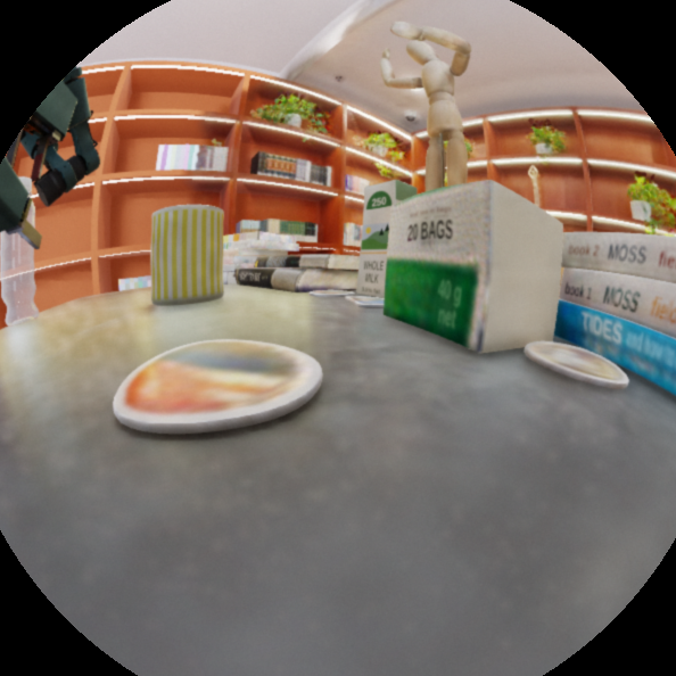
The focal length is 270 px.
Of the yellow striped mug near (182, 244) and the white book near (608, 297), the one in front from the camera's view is the white book.
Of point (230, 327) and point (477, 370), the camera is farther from point (230, 327).
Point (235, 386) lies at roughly 2.4 in from the camera.
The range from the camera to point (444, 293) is 4.8 in.
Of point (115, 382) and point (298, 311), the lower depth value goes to point (115, 382).
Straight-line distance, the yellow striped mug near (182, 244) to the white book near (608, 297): 12.4 in.
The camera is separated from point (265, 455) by 1.7 in.
